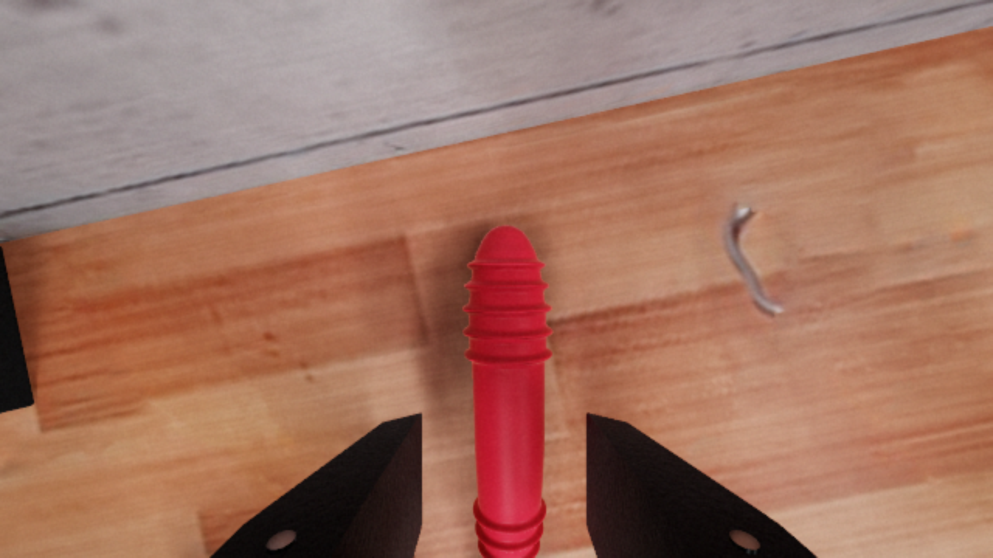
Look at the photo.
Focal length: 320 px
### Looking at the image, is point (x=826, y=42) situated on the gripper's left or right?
right

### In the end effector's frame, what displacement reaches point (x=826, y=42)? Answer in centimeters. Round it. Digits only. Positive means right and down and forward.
[8, -10, 1]

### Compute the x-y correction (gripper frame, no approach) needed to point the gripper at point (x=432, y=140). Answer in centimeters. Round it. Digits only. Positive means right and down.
[-2, -8]

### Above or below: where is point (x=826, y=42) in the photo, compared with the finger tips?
above

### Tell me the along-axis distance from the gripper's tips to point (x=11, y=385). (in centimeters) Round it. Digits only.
2

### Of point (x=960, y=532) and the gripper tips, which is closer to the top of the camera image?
the gripper tips

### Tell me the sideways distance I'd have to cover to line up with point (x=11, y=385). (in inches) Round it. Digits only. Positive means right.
-5

